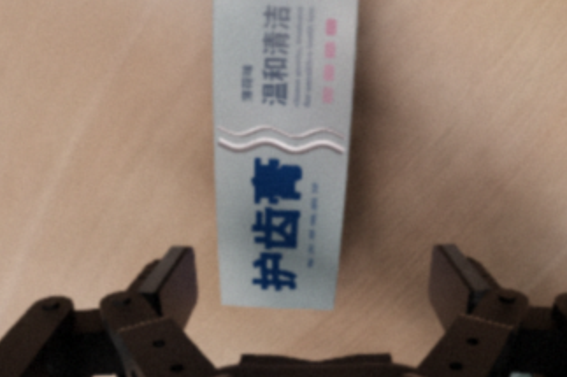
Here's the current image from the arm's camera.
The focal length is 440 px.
* **approach-axis distance from the gripper tips to the toothpaste box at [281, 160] (m):** 0.04
* **forward distance from fingertips along the approach axis to pixel [450, 155] (m):** 0.08
* **the toothpaste box alignment move from the gripper axis (m; positive means right and up):** -0.01, 0.03
* **planar fingertip move to pixel [450, 155] (m; count right and up as positive):** 0.07, 0.03
* **pixel [471, 71] from gripper fingertips (m):** 0.13
* **camera-to-pixel [158, 218] distance (m):** 0.24
* **pixel [158, 218] left or right of hand:** left
